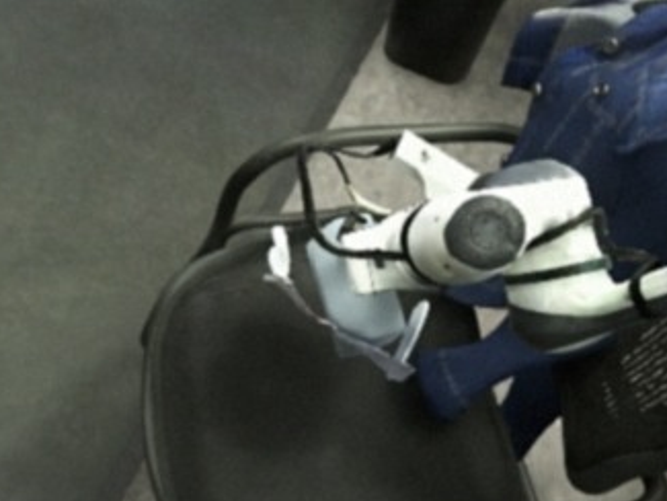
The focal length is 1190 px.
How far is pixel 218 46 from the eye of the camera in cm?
251.8

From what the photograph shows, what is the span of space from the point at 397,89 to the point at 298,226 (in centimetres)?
95.9

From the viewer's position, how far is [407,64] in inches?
100.63

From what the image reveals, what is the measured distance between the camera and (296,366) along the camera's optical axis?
1.588m

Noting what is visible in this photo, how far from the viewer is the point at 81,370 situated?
202.2 cm

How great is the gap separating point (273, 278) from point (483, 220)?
14.27 inches

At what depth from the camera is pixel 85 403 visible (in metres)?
1.988

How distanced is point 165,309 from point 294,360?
194mm

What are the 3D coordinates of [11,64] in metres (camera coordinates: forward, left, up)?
(2.386, 0.657, 0.380)

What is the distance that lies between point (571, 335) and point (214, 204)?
48.81 inches

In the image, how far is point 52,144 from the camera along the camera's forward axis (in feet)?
7.509

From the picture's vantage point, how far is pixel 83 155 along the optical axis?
2288 mm

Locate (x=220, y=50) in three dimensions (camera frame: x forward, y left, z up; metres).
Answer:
(2.512, 0.239, 0.422)

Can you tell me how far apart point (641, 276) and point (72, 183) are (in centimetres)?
138.9

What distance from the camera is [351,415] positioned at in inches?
61.80

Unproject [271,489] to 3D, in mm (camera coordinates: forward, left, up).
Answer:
(1474, 77, -296)

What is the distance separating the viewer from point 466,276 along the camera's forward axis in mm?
1102
